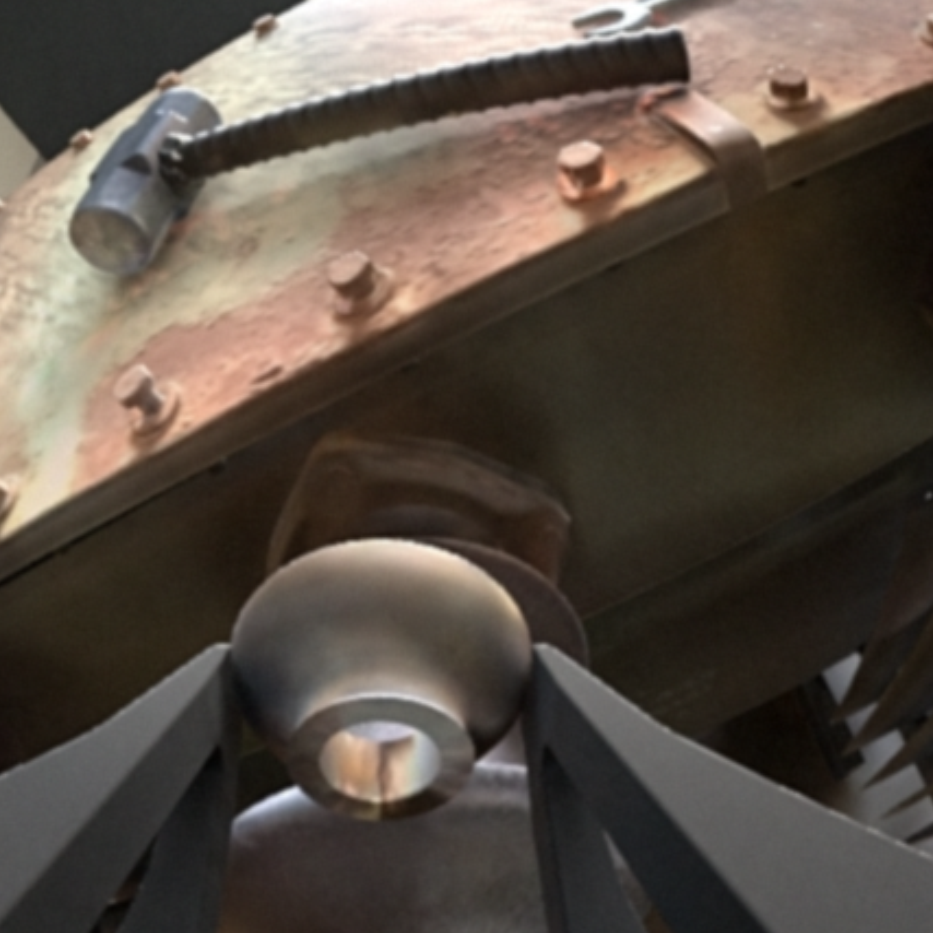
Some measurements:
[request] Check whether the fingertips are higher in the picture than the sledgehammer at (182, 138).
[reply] no
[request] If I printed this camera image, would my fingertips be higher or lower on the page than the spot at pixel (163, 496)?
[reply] lower
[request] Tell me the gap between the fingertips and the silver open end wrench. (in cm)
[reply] 33.3
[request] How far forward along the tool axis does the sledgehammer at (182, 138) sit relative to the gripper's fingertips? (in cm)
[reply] 30.0
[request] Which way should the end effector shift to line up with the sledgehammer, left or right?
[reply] left
